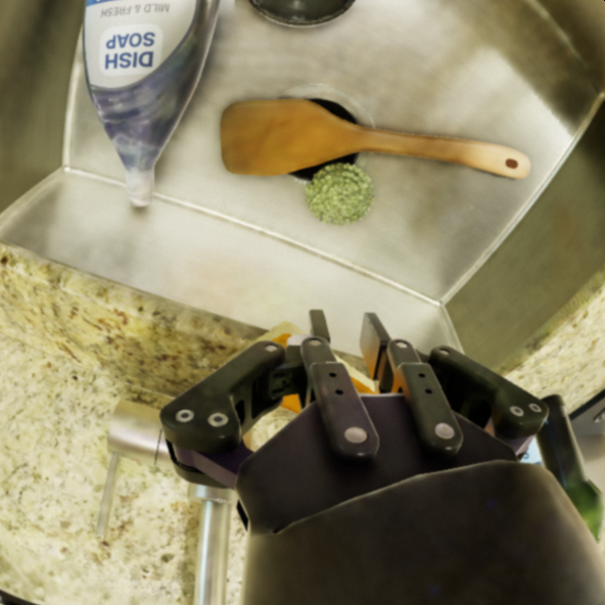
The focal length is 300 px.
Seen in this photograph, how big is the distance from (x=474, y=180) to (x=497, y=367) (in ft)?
0.68

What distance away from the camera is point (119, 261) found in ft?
0.70

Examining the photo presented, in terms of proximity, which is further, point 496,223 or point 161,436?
point 496,223

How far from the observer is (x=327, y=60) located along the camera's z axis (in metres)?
0.21

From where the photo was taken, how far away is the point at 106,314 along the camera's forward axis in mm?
197

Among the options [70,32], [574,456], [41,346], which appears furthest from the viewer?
[574,456]

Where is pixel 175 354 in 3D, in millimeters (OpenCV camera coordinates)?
(-103, 42, 231)

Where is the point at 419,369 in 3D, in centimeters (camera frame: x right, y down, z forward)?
(4.1, 2.3, 10.0)

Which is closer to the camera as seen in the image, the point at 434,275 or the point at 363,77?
the point at 363,77

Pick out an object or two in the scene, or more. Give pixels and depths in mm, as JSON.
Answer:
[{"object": "wooden spatula", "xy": [305, 137], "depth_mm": 254}, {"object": "dish soap bottle", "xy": [134, 28], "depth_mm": 129}, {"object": "green scrub brush", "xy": [326, 186], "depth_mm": 274}]

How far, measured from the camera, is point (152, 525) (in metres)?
0.19

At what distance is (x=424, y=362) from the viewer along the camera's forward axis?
124mm

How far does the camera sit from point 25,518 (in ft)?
0.43

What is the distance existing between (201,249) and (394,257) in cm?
22.6

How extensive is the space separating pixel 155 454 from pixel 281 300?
0.17 meters

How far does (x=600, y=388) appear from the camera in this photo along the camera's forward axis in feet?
1.17

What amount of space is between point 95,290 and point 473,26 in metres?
0.40

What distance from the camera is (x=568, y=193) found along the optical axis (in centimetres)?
23.7
